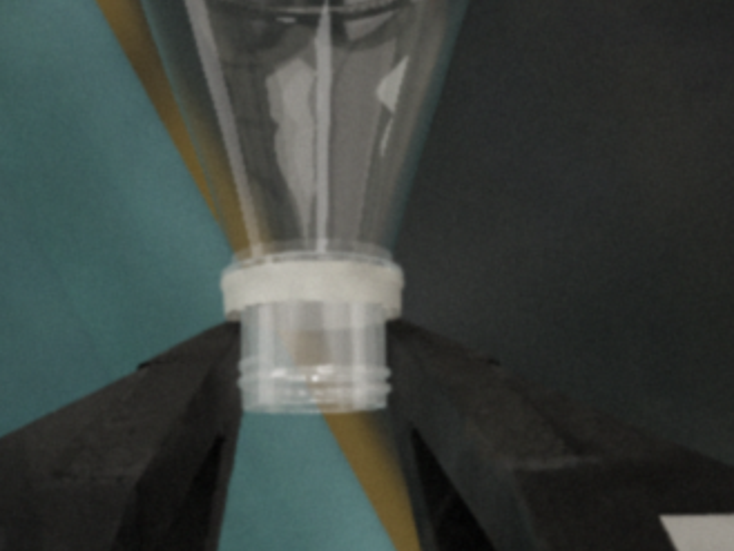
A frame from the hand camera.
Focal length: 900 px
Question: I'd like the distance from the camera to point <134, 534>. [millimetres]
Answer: 88 millimetres.

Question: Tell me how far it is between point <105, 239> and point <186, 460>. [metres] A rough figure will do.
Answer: Around 0.26 metres.

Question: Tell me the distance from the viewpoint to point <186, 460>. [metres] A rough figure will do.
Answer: Somewhere near 0.11 metres.

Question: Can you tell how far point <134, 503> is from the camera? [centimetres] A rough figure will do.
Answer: It's roughly 9 centimetres from the lens.

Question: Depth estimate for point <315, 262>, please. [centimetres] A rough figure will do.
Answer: Depth: 14 centimetres.

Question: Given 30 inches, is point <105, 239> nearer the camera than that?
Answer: Yes.

